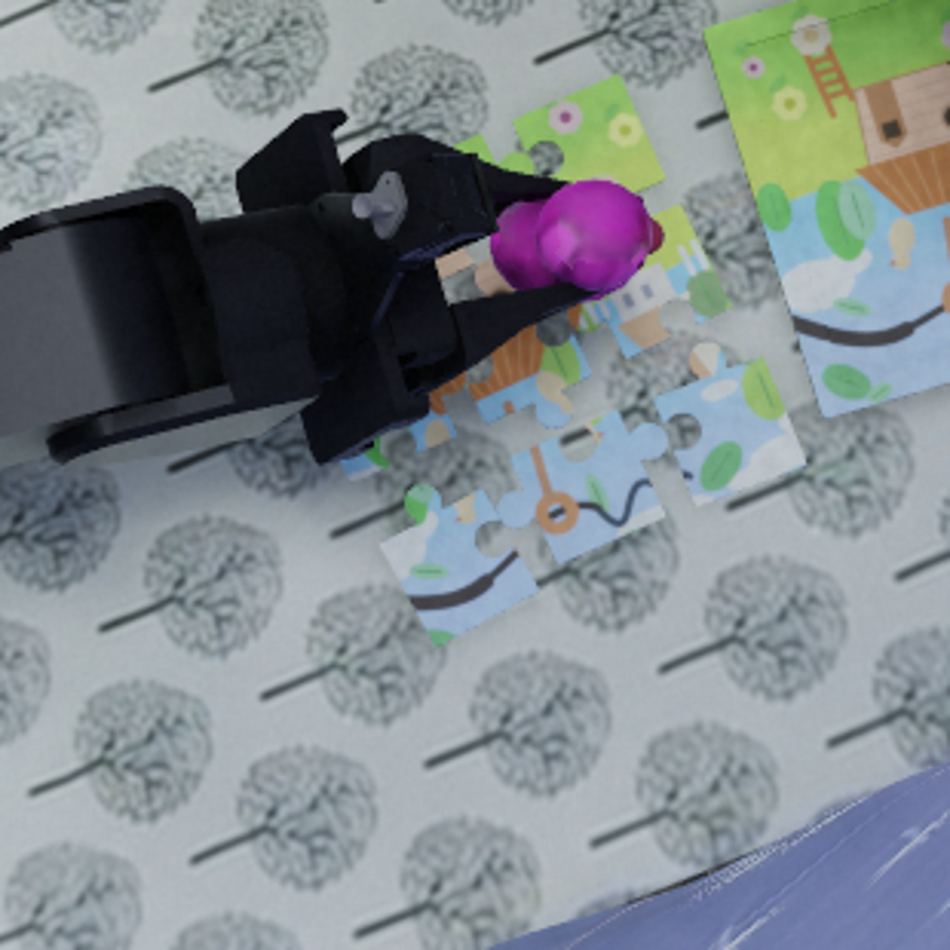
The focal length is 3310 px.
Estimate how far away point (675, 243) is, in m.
1.180
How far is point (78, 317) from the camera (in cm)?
99.4
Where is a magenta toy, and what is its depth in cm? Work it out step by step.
Location: (586, 228)
Edges: (497, 272), (652, 217)
Size in pixels = sqrt((652 - 497)**2 + (272 - 217)**2) = 164 px
Actual size ~ 5.5 cm
Depth = focal length * actual size / size in pixels = 3310 * 5.5 / 164 = 111.0 cm
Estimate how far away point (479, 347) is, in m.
1.034
